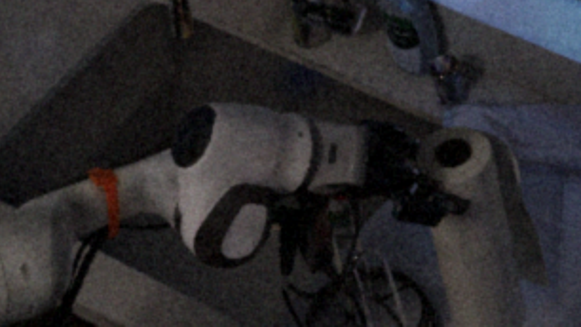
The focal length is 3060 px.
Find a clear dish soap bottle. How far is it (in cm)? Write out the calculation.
Position in the image: (414, 54)
Endpoints: (380, 11), (425, 0)
Apparent span = √((425 − 380)² + (11 − 0)²) = 46 px
True span ≈ 6.4 cm
Distance from the camera = focal length × true span ÷ apparent span = 3060 × 6.4 ÷ 46 = 425.7 cm
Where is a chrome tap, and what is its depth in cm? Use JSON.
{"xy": [310, 35], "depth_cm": 419.7}
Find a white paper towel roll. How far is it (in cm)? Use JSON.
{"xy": [483, 236], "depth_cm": 341.9}
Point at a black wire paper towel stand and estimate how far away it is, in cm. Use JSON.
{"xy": [393, 276], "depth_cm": 387.0}
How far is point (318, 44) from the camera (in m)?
4.21
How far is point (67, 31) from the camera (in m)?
4.34
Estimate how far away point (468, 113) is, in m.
4.02
